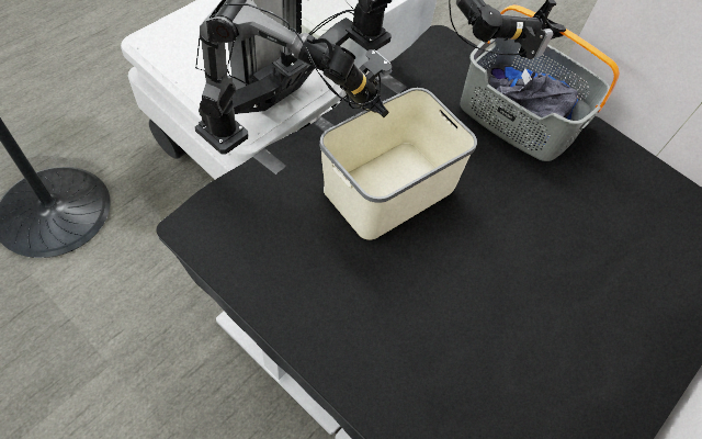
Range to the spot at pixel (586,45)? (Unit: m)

1.44 m

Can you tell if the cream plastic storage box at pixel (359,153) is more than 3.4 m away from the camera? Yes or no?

no

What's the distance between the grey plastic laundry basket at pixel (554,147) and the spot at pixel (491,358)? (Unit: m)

0.64 m

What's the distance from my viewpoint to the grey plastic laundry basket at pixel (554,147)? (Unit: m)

1.56 m

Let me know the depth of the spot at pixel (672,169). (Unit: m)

1.66 m

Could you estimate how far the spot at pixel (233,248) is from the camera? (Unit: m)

1.39 m

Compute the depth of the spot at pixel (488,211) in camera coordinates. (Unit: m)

1.52 m

